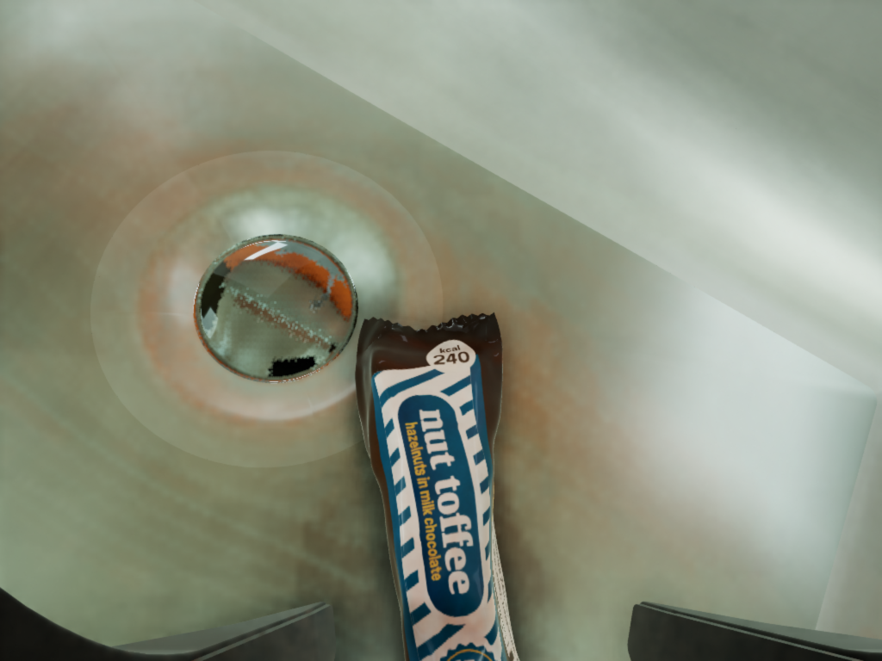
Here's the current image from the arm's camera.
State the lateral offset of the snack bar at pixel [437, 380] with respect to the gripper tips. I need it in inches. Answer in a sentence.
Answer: Centering the tool tip on the snack bar calls for a sideways translation of 0.3 inches to the left.
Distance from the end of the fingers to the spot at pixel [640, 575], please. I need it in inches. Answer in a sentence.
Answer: Right now, the spot at pixel [640, 575] is 2.3 inches from the gripper tips.
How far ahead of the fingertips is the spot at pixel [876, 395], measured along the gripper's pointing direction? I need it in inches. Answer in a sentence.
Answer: The gripper's remaining advance to be level with the spot at pixel [876, 395] is 3.0 inches.
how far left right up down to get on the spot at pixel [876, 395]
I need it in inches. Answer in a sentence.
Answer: The end effector points straight at the spot at pixel [876, 395] after shifting 4.8 inches to the right and 0.3 inches up.
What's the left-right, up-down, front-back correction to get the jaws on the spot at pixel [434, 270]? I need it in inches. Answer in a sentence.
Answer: The gripper-frame move from the fingertips to the spot at pixel [434, 270] is 0.4 inches to the left, 1.7 inches up and 3.3 inches forward.
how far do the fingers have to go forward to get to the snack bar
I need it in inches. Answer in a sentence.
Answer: In the gripper's forward direction, the gap from the tips to the snack bar measures 1.5 inches.
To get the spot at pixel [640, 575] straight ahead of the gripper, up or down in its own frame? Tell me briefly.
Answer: Move the gripper down.
